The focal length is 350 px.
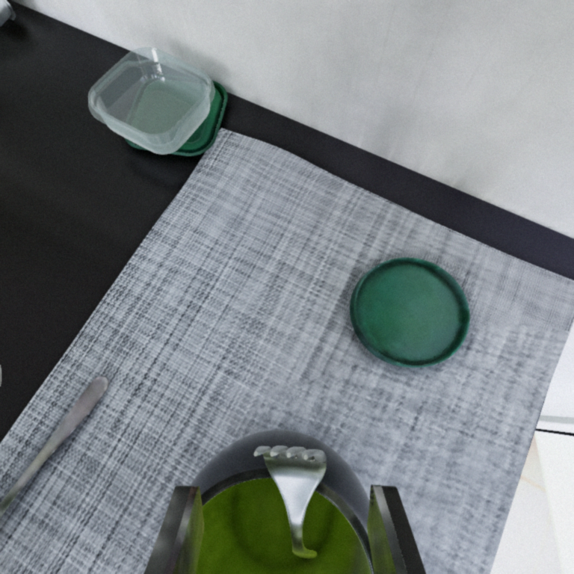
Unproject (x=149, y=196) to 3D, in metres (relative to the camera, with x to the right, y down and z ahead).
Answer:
(-0.122, -0.081, 0.314)

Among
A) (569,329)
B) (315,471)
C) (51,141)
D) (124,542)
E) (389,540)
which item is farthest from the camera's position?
(51,141)

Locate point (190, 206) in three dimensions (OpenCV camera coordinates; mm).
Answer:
(-83, -70, 305)

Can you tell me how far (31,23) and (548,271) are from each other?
1.862 ft

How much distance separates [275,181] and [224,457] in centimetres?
22.3

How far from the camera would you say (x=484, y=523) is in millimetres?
232

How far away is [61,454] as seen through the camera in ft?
0.822

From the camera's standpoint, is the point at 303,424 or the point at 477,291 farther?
the point at 477,291

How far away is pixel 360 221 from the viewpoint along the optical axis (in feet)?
0.982

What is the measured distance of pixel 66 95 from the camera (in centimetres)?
35.1

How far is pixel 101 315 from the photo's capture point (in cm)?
28.0

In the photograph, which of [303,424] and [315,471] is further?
[303,424]

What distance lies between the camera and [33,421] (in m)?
0.258

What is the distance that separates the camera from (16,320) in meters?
0.283

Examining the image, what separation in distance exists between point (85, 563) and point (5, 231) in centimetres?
26.7

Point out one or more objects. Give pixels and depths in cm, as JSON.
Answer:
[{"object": "small food container", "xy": [152, 78], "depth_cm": 33.9}, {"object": "fork", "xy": [282, 465], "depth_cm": 13.6}, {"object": "round green disc", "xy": [421, 332], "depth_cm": 26.8}]

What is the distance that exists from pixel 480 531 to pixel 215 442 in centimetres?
18.5

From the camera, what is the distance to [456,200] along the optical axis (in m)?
0.306
